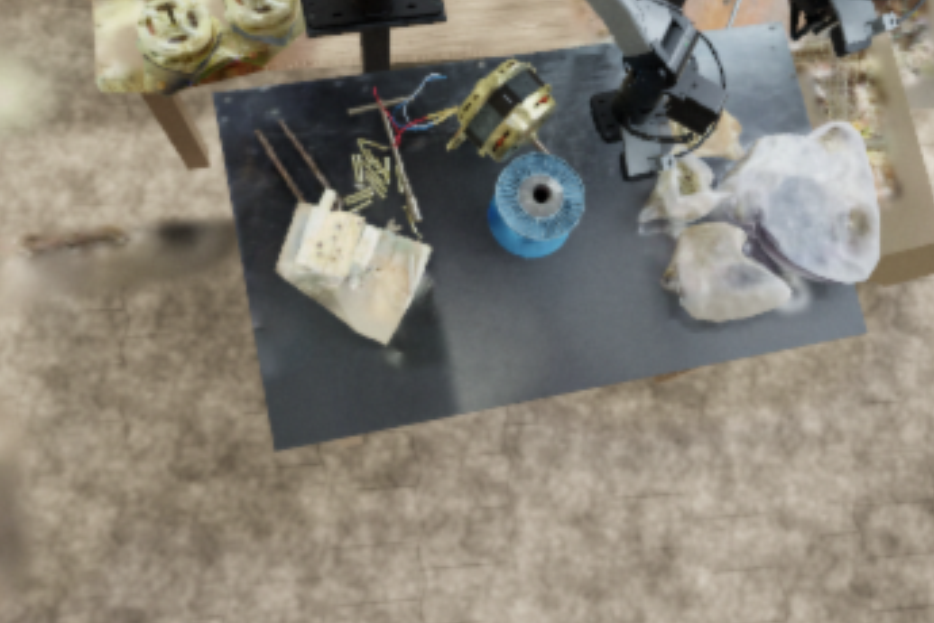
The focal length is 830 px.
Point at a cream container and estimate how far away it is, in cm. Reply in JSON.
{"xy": [345, 277], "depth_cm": 110.2}
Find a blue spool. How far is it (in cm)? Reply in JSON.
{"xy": [534, 193], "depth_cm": 115.7}
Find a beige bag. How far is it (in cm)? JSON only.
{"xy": [713, 285], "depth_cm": 119.9}
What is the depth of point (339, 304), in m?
1.100
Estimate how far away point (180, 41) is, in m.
1.356
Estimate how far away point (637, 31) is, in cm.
96.3
